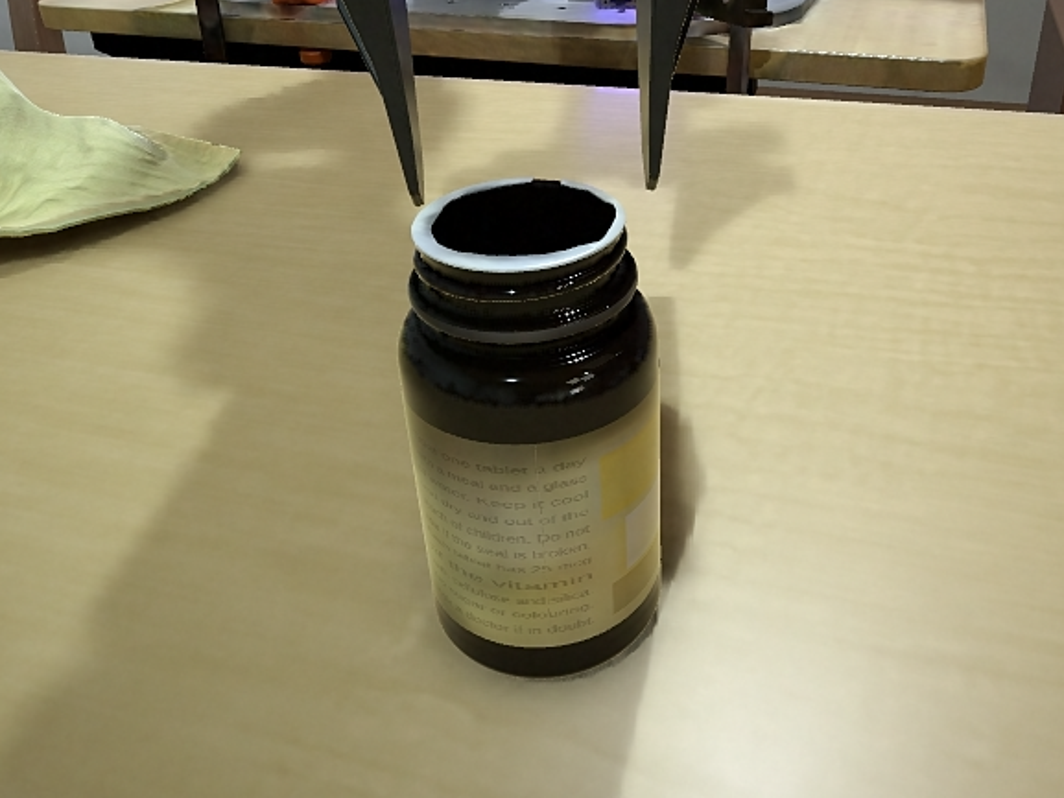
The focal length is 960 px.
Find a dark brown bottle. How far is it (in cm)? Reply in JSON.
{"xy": [520, 417], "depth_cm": 15.4}
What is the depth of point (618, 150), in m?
0.433
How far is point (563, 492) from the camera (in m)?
0.162
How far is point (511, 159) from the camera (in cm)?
42.7
